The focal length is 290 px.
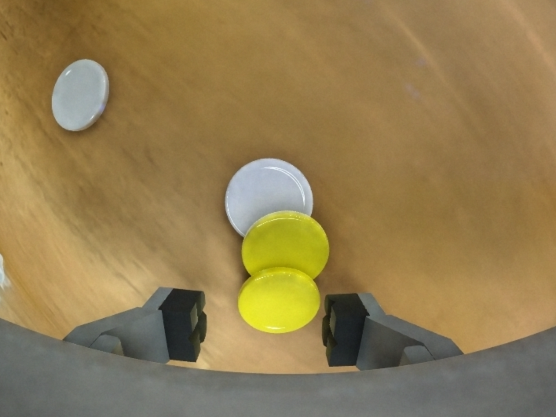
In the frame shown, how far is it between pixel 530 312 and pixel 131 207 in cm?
20.2

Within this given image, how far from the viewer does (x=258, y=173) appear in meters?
0.095

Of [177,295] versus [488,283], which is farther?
[488,283]

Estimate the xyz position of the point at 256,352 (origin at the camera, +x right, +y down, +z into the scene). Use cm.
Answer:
(-0.9, 6.0, 11.1)

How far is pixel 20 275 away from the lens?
108 mm

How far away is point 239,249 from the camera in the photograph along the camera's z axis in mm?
103

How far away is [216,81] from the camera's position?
0.306ft

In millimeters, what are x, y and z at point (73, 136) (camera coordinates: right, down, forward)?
(-83, -29, 96)

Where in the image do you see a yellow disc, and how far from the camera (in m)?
(296, 294), 0.098 m

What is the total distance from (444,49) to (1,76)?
0.677 feet

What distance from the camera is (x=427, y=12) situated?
87 mm

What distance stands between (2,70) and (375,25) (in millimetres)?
177

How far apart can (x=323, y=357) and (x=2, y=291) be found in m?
0.178

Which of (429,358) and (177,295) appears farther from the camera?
(177,295)

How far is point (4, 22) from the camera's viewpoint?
0.084m

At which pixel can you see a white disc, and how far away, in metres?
(83, 77), 0.088 metres

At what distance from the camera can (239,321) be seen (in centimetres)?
10.9

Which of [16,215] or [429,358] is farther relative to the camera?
[16,215]

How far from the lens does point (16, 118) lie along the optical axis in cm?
9.4
